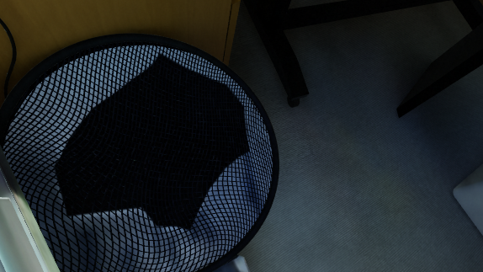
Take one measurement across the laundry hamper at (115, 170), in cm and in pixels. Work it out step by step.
Physical span ≈ 37.1 cm
Edge pixels: (33, 209), (260, 102)
Span in the image = √((260 − 33)² + (209 − 102)²) = 251 px
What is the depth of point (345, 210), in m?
0.95
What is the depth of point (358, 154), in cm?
103.7
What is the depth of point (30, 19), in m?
0.33
